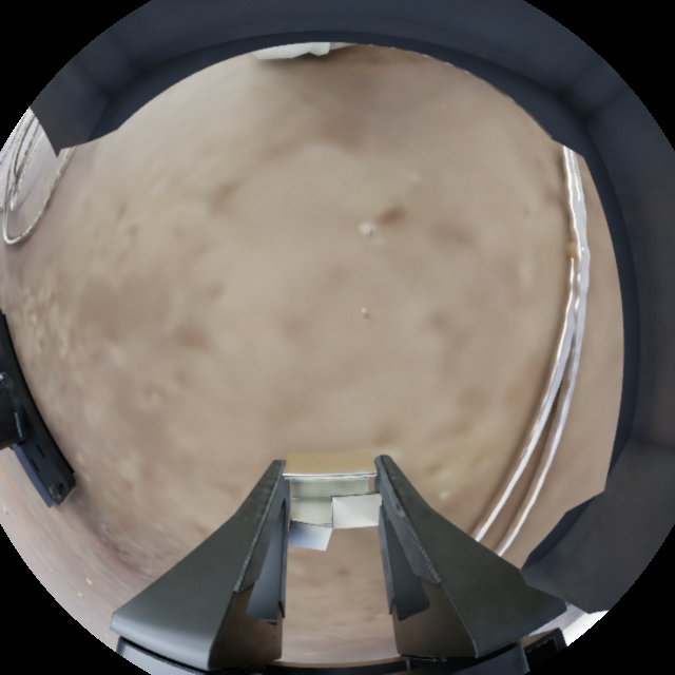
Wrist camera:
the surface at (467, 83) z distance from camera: 11.3 centimeters.
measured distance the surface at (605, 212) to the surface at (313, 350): 12.2 centimeters.
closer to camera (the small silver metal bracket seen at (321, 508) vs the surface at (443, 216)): The small silver metal bracket seen at (321, 508).
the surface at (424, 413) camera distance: 13.2 centimeters.
